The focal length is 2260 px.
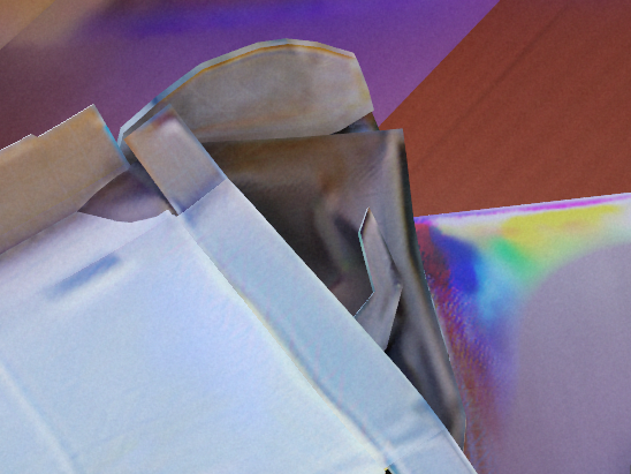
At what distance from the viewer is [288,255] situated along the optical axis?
75.1cm

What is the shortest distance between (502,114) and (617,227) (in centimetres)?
99.2

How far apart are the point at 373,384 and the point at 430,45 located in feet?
3.876

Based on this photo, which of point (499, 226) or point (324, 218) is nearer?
point (324, 218)

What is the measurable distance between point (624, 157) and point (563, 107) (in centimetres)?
7.0

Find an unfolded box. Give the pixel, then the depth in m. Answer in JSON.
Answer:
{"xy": [187, 382], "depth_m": 0.736}

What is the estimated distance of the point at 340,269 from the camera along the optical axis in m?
0.766

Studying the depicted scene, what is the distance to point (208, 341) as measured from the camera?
0.744 m

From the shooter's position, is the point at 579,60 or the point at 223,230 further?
the point at 579,60

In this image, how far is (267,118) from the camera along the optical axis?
32.07 inches

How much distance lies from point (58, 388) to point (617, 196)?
23.6cm

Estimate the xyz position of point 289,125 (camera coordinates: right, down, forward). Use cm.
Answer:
(-0.9, -4.1, 82.0)

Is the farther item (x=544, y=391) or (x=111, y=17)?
(x=111, y=17)

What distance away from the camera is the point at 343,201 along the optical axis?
30.72 inches

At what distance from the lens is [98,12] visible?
75.06 inches

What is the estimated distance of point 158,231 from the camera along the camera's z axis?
774 mm

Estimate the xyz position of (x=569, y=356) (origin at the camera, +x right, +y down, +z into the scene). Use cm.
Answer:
(9.0, 4.3, 80.3)

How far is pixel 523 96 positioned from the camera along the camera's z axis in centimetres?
183.8
